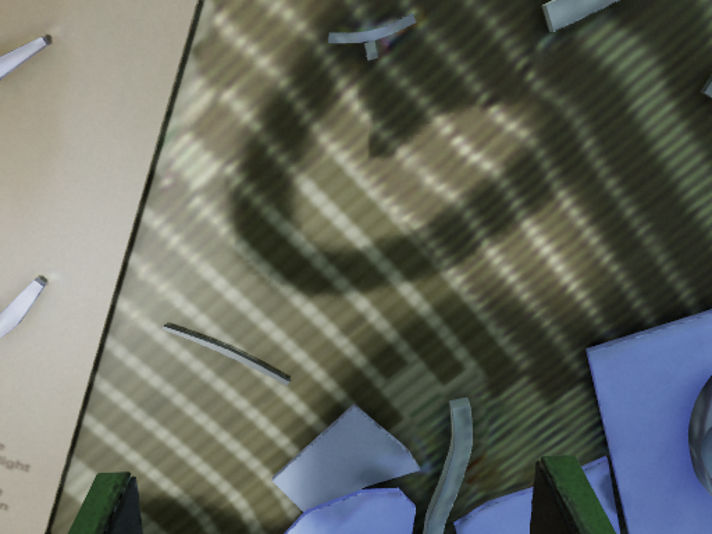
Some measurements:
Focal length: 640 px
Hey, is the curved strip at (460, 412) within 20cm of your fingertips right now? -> yes
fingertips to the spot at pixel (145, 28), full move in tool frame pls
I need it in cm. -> 6.9cm left, 9.8cm up, 13.3cm forward
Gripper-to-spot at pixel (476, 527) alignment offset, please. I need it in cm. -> 7.2cm right, 14.4cm down
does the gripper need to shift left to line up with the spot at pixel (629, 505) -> no
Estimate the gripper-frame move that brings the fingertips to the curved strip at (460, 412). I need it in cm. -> 6.0cm right, 7.2cm down, 12.9cm forward
